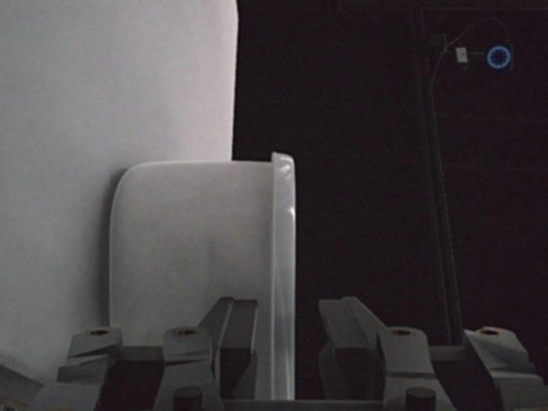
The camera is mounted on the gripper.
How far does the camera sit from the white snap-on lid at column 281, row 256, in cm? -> As far as I can tell, the white snap-on lid at column 281, row 256 is 19.8 centimeters from the camera.
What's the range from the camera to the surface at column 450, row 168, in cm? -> Along the camera's viewing axis, the surface at column 450, row 168 is 144.8 centimeters out.
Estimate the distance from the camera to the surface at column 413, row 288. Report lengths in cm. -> From the lens, the surface at column 413, row 288 is about 135.2 centimeters away.
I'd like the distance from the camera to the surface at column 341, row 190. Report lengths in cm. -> From where the picture was taken, the surface at column 341, row 190 is about 147.5 centimeters away.
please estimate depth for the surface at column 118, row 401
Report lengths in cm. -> The camera is separated from the surface at column 118, row 401 by 13.4 centimeters.
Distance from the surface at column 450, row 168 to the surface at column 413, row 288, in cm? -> The distance from the surface at column 413, row 288 to the surface at column 450, row 168 is 30.4 centimeters.
